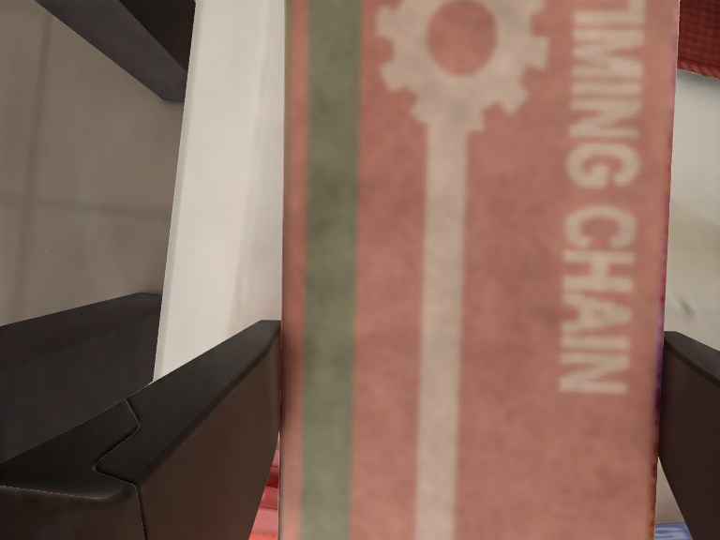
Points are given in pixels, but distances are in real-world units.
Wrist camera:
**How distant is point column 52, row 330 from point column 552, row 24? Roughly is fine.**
~107 cm.

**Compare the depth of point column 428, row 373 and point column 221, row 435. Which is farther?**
Point column 428, row 373.

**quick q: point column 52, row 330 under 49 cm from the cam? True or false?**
False.

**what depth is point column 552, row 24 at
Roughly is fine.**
~10 cm.

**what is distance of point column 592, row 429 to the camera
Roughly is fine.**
~10 cm.

